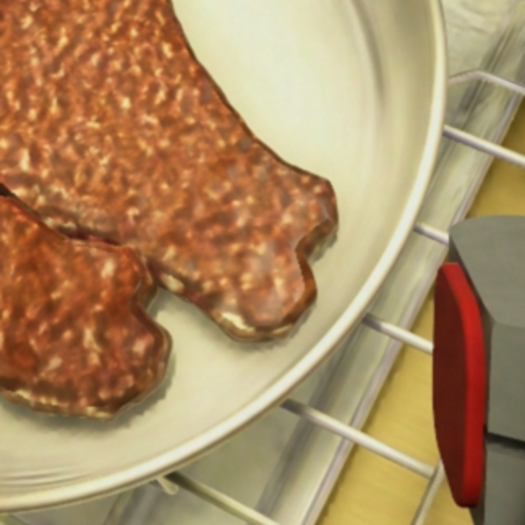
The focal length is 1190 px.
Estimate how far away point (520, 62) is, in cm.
37.4
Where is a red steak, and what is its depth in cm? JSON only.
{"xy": [46, 26], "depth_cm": 30.7}
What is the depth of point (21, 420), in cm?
28.0
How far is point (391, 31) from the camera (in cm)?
29.9
